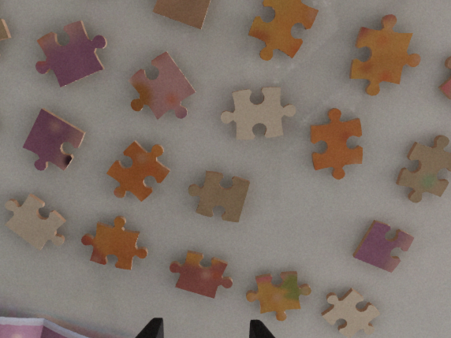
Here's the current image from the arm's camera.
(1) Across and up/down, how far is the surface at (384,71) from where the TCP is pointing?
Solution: Right by 62 mm and up by 74 mm.
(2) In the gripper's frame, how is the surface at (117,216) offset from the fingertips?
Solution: Left by 36 mm, up by 17 mm and forward by 44 mm.
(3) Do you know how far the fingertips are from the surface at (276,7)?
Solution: 107 mm.
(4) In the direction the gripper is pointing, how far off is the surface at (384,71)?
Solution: 42 mm.
